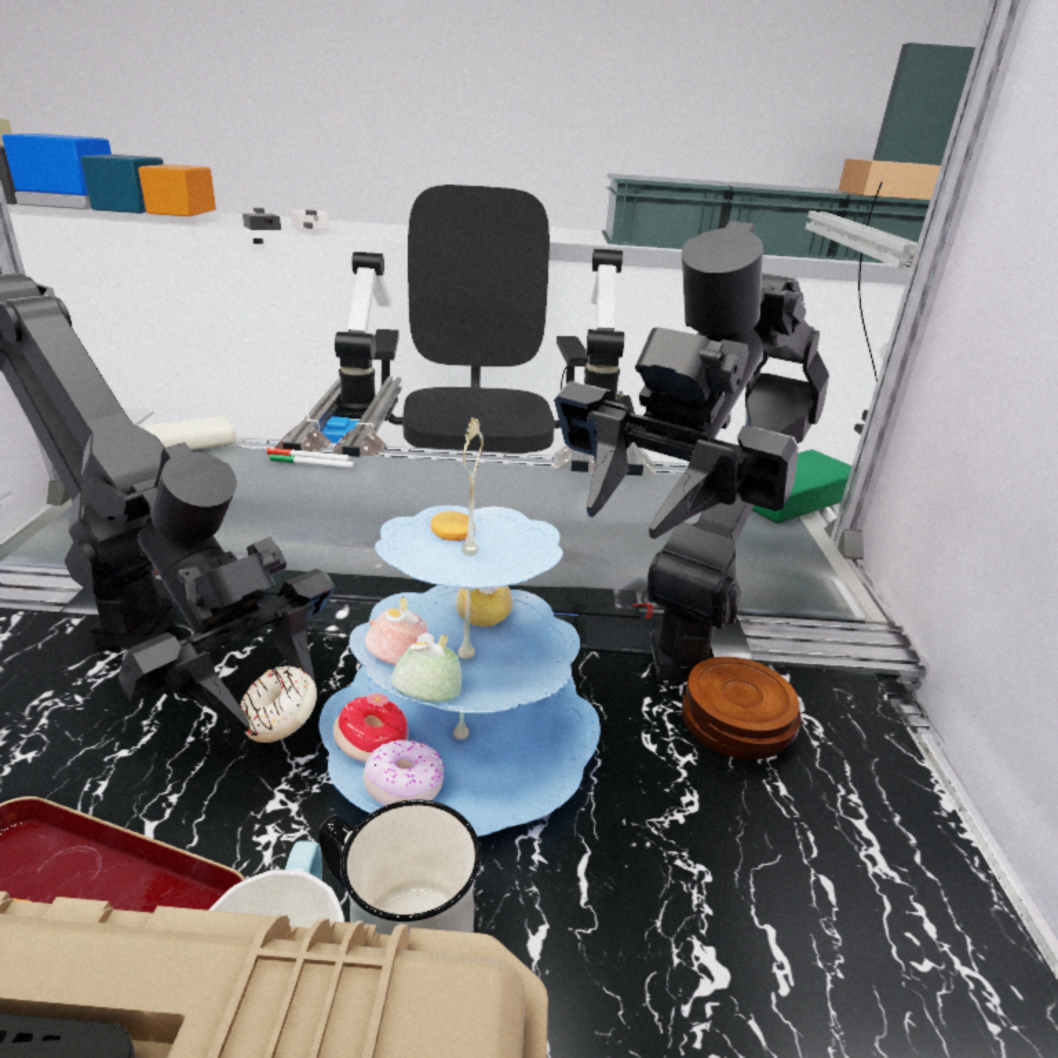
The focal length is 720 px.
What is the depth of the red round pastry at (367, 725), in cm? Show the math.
True size ≈ 6.4 cm
Opposite edges: (336, 742), (400, 709)
Size in the image = sqrt((400 - 336)^2 + (742 - 709)^2) = 72 px
Depth = focal length * true size / size in the image = 720 * 6.4 / 72 = 64.0 cm
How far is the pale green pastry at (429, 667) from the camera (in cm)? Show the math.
True size ≈ 5.1 cm
Opposite edges: (395, 667), (459, 667)
Size in the image = 459 - 395 = 64 px
Depth = focal length * true size / size in the image = 720 * 5.1 / 64 = 57.4 cm
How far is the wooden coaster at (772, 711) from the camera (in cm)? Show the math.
True size ≈ 10.9 cm
Opposite edges: (687, 679), (797, 715)
Size in the image = sqrt((797 - 687)^2 + (715 - 679)^2) = 116 px
Depth = focal length * true size / size in the image = 720 * 10.9 / 116 = 67.7 cm
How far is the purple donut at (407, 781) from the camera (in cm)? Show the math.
True size ≈ 6.9 cm
Opposite edges: (363, 776), (444, 766)
Size in the image = sqrt((444 - 363)^2 + (776 - 766)^2) = 82 px
Depth = focal length * true size / size in the image = 720 * 6.9 / 82 = 60.6 cm
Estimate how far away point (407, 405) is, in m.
2.329
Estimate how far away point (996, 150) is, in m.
0.813
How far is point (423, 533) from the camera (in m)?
0.640
